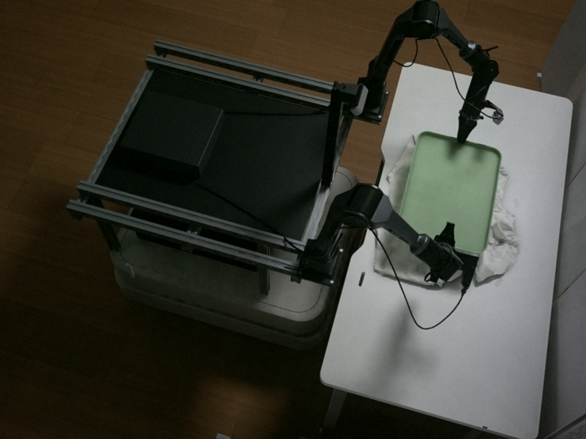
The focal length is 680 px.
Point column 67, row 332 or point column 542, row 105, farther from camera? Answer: Point column 67, row 332 lies farther out.
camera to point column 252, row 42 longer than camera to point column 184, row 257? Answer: yes
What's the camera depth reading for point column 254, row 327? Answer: 251 cm from the camera.
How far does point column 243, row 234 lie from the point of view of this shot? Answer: It's about 200 cm away.
